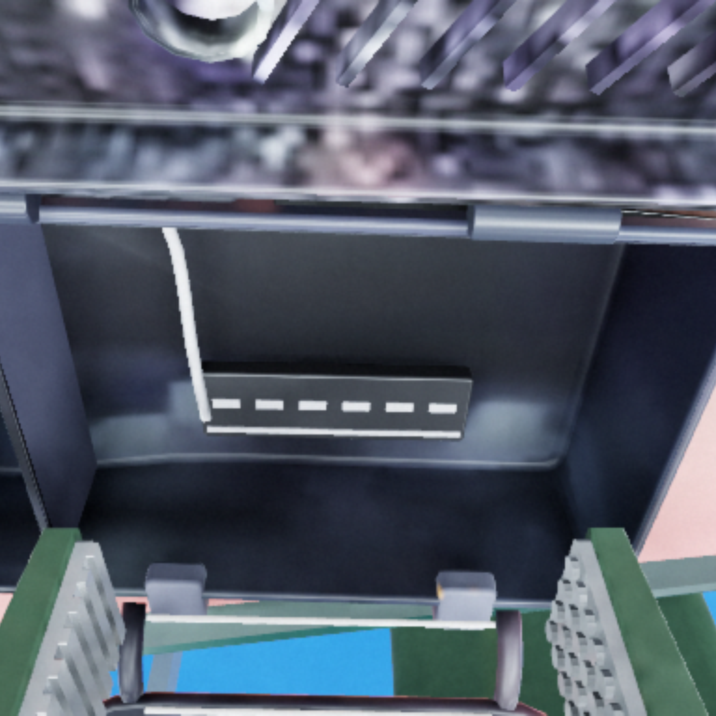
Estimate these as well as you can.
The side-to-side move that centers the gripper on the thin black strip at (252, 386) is 0.6 inches left.
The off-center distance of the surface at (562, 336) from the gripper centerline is 1.6 inches right.
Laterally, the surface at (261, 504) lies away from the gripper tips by 0.6 inches left.
